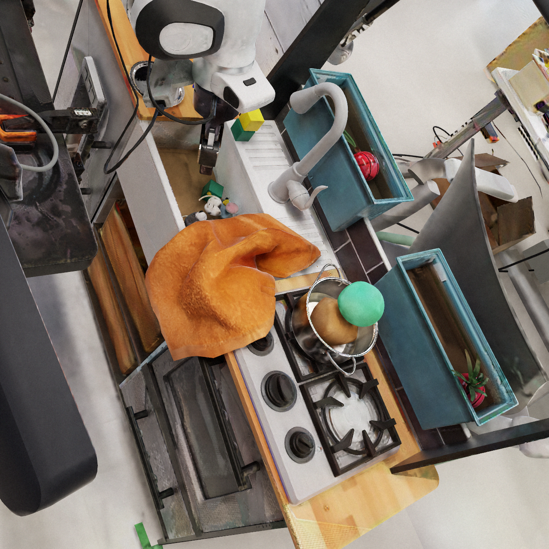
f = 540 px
Tell me the distance between the camera and the faucet located at 310,95. (Unit: cm)
85.9 centimetres
Tell me whether the green ball located at 361,301 is closer to the camera than the oven drawer located at 178,523. Yes or no?
Yes
Depth to the orange towel located at 223,309, please. (Unit: cm)
76.5 centimetres
